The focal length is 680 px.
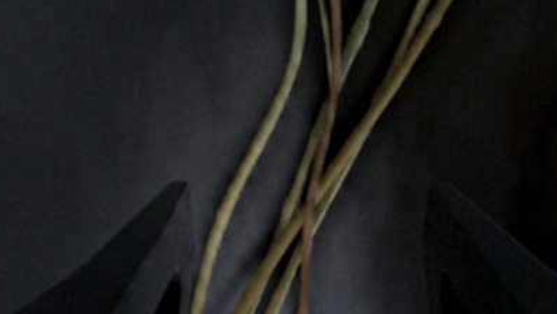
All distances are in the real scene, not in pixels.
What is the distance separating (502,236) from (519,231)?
7.78 inches

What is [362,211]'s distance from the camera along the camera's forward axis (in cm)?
26.3

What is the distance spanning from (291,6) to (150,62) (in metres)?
0.052

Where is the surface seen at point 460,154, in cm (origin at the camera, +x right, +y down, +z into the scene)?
(6.9, -0.1, 25.9)

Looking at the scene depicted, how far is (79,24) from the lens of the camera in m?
0.226

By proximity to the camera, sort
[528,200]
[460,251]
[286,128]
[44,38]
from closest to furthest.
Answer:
[460,251], [44,38], [286,128], [528,200]

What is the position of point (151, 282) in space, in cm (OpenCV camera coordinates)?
(-1.6, 1.6, 8.9)

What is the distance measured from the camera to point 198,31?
232 millimetres

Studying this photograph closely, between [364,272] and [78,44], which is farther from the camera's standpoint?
[364,272]

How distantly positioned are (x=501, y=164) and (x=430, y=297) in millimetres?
163

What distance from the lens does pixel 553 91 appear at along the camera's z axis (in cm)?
25.5

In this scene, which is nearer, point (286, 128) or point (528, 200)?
point (286, 128)

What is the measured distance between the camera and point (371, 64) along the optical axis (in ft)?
0.796

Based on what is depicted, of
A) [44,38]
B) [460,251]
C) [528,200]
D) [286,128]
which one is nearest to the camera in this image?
[460,251]

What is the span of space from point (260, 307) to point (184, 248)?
169 mm

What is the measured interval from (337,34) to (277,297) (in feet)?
0.343

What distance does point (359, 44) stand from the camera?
23.2 cm

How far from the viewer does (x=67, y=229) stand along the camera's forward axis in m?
0.251

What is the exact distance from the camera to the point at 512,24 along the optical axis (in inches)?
9.60

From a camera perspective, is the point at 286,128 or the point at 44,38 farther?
the point at 286,128

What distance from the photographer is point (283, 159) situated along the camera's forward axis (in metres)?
0.252

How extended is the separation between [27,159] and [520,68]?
180mm

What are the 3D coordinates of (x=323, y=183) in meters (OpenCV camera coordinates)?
(0.016, 0.009, 0.248)
